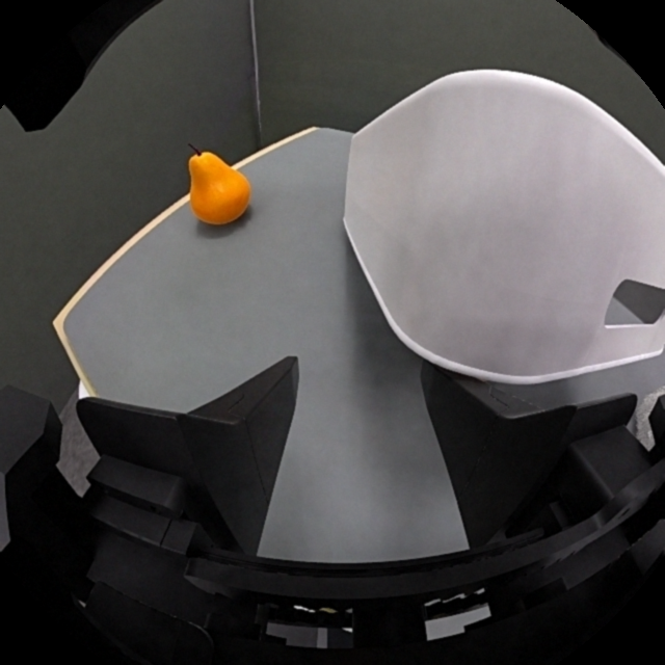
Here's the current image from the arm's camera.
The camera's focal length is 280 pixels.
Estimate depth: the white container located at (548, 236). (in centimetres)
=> 5.1
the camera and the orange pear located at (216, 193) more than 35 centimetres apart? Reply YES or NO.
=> NO.
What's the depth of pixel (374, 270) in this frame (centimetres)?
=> 12.5
